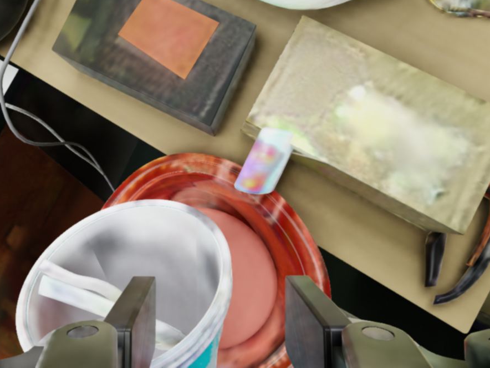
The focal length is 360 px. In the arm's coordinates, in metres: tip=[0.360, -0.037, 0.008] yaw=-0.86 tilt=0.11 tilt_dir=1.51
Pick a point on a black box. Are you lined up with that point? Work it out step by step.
Black box: pixel (168, 65)
Spot straight below the gripper: (224, 278)
Offset right in the image ≈ -0.041 m
Offset up in the image ≈ 0.128 m
Image right, in the arm's axes = (cos(yaw), sin(yaw)) = (cos(-0.86), sin(-0.86)) = (0.652, -0.758)
Image up, in the arm's axes = (-sin(yaw), cos(yaw)) = (0.758, 0.652)
Move = offset right × image right + offset up × image up = -0.041 × (0.652, -0.758) + 0.128 × (0.758, 0.652) = (0.070, 0.115) m
Goal = tip + move = (0.360, -0.037) + (0.070, 0.115) = (0.430, 0.078) m
Length of the move = √(0.070² + 0.115²) = 0.135 m
Lined up (within 0.02 m)? 0.135 ≥ 0.02, so no
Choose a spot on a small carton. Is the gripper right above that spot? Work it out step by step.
Small carton: pixel (401, 169)
Spot straight below the gripper: (224, 278)
Offset right in the image ≈ 0.115 m
Offset up in the image ≈ 0.053 m
Image right, in the arm's axes = (cos(yaw), sin(yaw)) = (cos(-0.86), sin(-0.86)) = (0.652, -0.758)
Image up, in the arm's axes = (-sin(yaw), cos(yaw)) = (0.758, 0.652)
Move = offset right × image right + offset up × image up = 0.115 × (0.652, -0.758) + 0.053 × (0.758, 0.652) = (0.115, -0.053) m
Goal = tip + move = (0.360, -0.037) + (0.115, -0.053) = (0.475, -0.090) m
Length of the move = √(0.115² + (-0.053)²) = 0.127 m
Lined up (within 0.02 m)? 0.127 ≥ 0.02, so no
